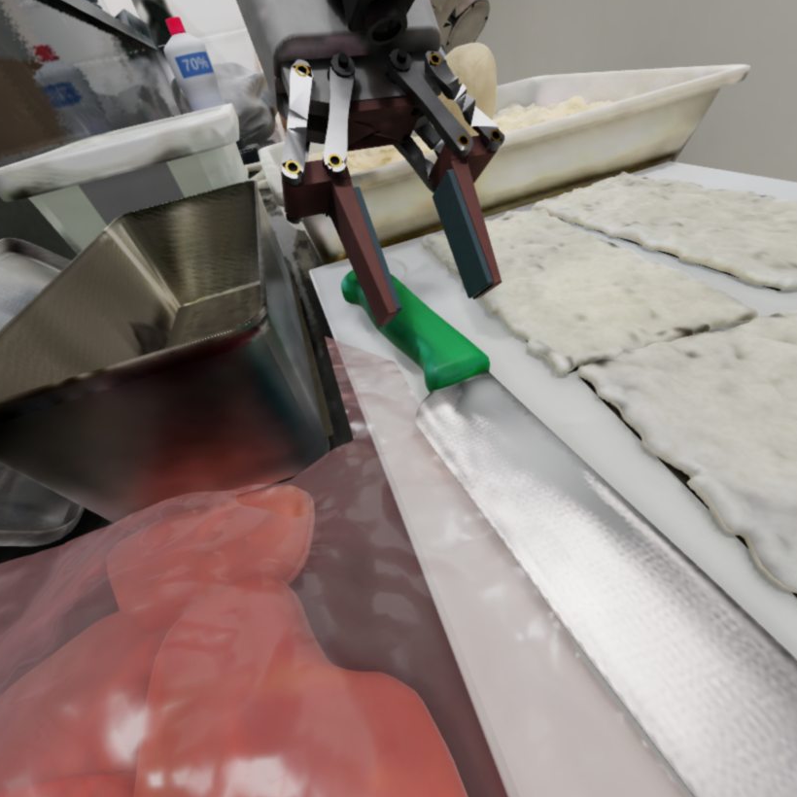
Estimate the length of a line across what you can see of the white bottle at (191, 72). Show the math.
Actual span ≈ 8.5 cm
Edges: (176, 79), (211, 64)
Span in pixels = √((211 - 176)² + (79 - 64)²) = 38 px
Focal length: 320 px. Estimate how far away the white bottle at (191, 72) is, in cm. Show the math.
Distance = focal length × actual span / span in pixels = 320 × 8.5 / 38 = 71.6 cm
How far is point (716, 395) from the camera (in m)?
0.132
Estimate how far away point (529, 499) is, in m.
0.116
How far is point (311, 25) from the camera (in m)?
0.135
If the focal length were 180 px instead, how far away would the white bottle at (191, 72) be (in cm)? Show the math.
Distance = focal length × actual span / span in pixels = 180 × 8.5 / 38 = 40.3 cm
